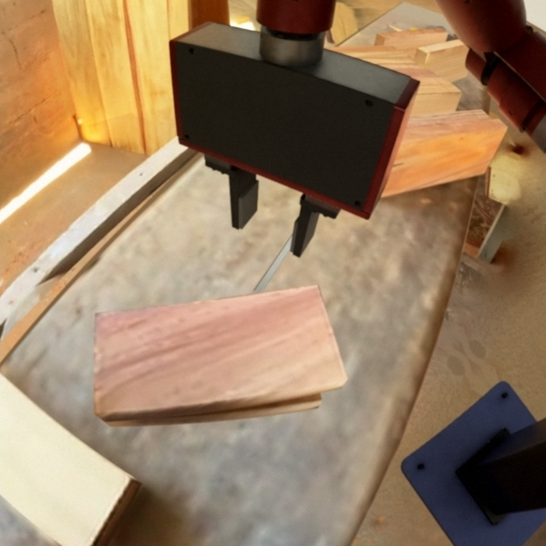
**The surface at (x=266, y=116) vs the wooden block located at (x=422, y=118): is the first one farther from the camera?**
No

**How far is the cream block located at (x=49, y=467) from me, looking through this camera? Roughly is fine. Tell me briefly.**
Close to 0.23 m.

**Estimate how far the cream block located at (x=49, y=467) lies from the surface at (x=281, y=175) in the physical scene. Roughly is fine. Tell me briefly.**
Just about 0.26 m.

**Can you tell how far the surface at (x=308, y=22) is from the camera? Roughly is fine. Tell me briefly.**
0.17 m from the camera.

**What is the distance between the camera and the surface at (x=165, y=348)? Roughly is fine. Tell me briefly.**
Somewhere near 0.26 m.

